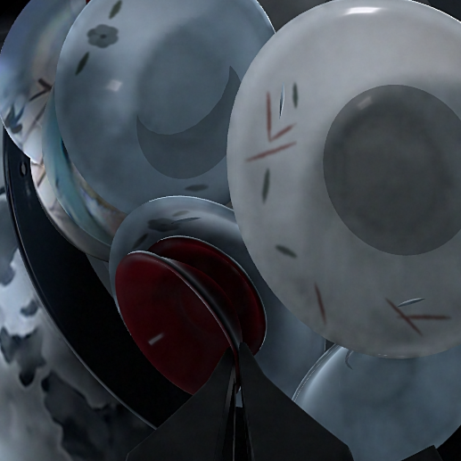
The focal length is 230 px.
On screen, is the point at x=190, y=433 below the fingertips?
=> yes
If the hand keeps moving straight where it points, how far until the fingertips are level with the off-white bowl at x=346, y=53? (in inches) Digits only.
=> 0.3
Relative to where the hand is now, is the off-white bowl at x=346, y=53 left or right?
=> right
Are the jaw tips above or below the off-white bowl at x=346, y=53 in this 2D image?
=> below
